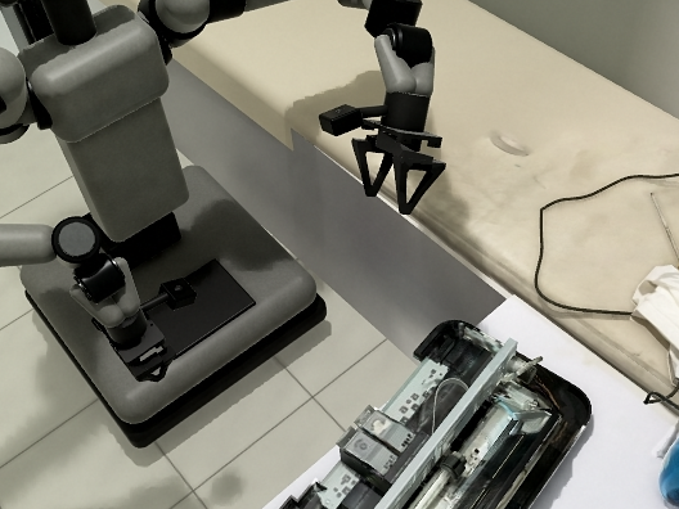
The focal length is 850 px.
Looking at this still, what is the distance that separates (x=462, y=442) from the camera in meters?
1.147

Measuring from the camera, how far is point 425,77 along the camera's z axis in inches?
41.35

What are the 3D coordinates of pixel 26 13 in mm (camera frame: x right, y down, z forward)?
(-463, -357, 1258)

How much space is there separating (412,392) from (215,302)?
24.09 inches

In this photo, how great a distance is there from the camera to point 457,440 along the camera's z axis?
3.773 ft

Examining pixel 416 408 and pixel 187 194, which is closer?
pixel 416 408

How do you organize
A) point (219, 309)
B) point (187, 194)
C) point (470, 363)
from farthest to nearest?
point (219, 309)
point (187, 194)
point (470, 363)

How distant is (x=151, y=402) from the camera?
5.286ft

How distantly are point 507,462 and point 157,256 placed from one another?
0.962 m

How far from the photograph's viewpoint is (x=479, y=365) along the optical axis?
4.068ft

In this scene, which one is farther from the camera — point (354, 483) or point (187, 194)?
point (187, 194)

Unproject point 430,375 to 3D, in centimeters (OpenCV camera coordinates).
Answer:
(13.2, 17.6, 122.7)

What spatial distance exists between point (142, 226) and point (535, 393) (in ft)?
2.509

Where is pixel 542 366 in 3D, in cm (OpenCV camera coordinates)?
(29.7, 16.5, 123.8)

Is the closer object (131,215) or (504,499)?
(504,499)

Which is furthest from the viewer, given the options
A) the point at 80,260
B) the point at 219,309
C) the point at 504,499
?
the point at 219,309

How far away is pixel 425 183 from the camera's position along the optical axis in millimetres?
1045

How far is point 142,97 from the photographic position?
130.6cm

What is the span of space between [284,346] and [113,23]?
2.584 feet

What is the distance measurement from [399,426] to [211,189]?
36.67 inches

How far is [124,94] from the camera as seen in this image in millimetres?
1281

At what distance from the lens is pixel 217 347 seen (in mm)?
1661

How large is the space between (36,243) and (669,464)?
2.858 ft
